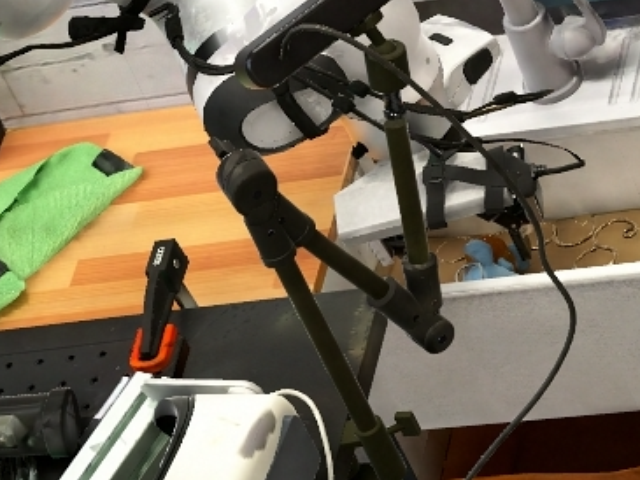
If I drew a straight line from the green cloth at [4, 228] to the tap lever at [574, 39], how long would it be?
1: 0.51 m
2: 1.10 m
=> 1
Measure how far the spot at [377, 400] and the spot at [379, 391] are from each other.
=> 0.01 m
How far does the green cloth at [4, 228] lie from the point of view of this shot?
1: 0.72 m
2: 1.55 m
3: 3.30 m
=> 3
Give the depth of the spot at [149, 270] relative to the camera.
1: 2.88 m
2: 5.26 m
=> 1
